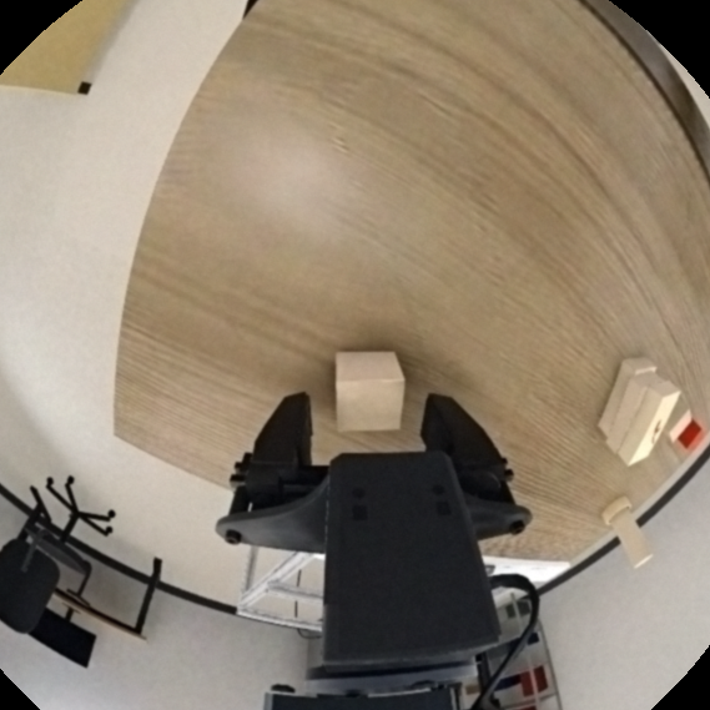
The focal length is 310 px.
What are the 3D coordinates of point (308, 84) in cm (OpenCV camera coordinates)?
(-1.8, -11.7, 9.9)

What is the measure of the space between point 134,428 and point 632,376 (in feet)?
1.161

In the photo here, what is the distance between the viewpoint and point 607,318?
153 mm

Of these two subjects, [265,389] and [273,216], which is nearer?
[273,216]

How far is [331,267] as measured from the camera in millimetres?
140

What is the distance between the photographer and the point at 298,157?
0.115m

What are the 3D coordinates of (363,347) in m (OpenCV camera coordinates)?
(0.004, -0.004, 0.160)

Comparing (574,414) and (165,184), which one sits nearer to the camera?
(165,184)

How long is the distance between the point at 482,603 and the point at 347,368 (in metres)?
0.115

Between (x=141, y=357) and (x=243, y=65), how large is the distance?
0.166 meters

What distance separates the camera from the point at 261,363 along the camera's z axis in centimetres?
16.3

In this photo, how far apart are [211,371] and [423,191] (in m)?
0.143

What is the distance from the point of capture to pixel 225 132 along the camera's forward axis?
0.350 feet

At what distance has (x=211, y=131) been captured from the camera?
4.16 inches

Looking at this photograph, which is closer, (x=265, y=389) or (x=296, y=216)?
(x=296, y=216)

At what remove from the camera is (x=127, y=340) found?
5.98 inches

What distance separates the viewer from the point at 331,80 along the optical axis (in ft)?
0.323

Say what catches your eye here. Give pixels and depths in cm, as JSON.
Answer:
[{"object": "beige cylinder", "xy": [624, 517], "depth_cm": 24.4}, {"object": "off-white block", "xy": [379, 381], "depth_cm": 13.5}]
